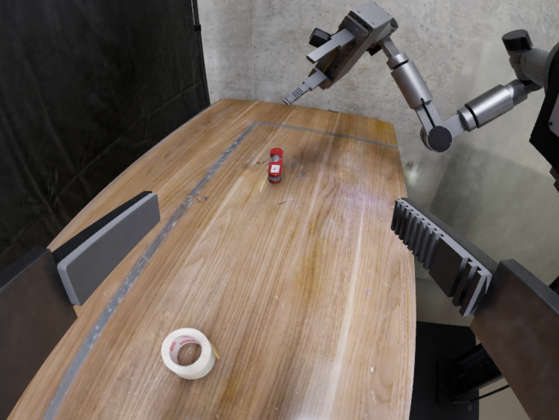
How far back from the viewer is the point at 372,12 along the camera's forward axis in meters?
0.290

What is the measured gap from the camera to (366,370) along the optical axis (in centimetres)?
29.5

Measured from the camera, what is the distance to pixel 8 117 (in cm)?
27.6

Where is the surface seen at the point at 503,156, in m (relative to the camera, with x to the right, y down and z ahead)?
(0.953, -0.228, 0.814)

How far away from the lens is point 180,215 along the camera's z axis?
0.510 meters

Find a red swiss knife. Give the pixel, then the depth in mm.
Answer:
(276, 176), 578 mm

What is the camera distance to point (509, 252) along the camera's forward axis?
1068 mm

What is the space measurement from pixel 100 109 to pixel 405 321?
79.2 cm

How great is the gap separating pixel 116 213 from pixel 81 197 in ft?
2.050

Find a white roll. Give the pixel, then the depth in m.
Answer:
(170, 342), 0.289 m

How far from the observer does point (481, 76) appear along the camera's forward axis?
677 mm

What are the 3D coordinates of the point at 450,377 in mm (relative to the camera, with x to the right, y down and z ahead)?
(602, 587, 650)

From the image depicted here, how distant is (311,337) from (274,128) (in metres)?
0.663

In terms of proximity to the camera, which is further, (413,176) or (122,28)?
(413,176)

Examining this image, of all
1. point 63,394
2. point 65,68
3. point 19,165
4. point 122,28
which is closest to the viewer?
point 63,394

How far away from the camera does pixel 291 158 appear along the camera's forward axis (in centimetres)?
68.3

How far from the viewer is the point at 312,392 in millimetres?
274

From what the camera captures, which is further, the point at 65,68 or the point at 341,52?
the point at 65,68

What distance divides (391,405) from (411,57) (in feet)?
3.248
